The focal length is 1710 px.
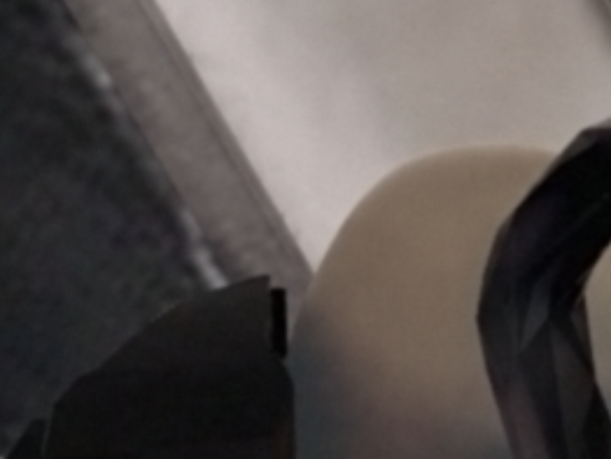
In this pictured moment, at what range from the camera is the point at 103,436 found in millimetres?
131

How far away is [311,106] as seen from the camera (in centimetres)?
21.2

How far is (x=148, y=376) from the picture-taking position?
141mm

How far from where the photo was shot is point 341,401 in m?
0.149

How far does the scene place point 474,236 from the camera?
5.81 inches

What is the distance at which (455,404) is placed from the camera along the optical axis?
14.3 centimetres

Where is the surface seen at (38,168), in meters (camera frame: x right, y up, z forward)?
(-0.033, 0.007, 0.213)

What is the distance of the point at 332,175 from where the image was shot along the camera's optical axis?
214 mm

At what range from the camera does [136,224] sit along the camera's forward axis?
0.214 meters

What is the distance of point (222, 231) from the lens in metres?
0.213
